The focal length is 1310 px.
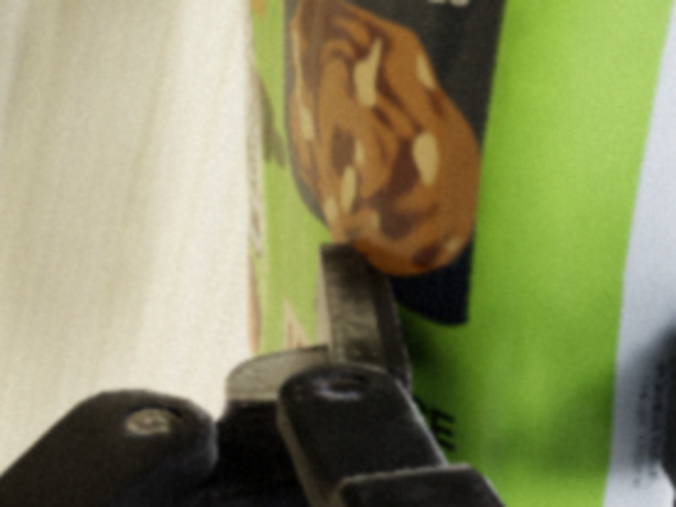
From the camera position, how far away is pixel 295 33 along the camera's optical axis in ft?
0.581

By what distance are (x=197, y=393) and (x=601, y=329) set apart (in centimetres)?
24.8

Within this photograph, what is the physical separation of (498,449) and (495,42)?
0.154ft

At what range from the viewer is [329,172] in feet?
0.553

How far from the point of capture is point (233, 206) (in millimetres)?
359

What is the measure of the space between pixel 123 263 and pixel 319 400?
18.4 centimetres

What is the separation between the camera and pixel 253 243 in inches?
8.98

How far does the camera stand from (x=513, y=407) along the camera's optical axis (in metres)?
0.147

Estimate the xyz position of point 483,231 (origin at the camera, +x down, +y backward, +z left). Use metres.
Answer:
(-0.002, -0.139, -0.015)

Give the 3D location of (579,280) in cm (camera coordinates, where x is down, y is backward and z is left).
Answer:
(0.3, -14.2, -2.6)

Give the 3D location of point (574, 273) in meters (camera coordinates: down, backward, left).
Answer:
(0.002, -0.141, -0.025)

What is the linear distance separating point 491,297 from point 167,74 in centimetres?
16.2

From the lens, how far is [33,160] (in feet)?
0.795

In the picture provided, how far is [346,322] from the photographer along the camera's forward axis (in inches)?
5.63

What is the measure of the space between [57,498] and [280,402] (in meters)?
0.025

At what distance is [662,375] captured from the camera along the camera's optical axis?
151 millimetres

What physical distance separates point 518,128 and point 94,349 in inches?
7.23

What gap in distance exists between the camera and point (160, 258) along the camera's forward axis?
0.319 metres
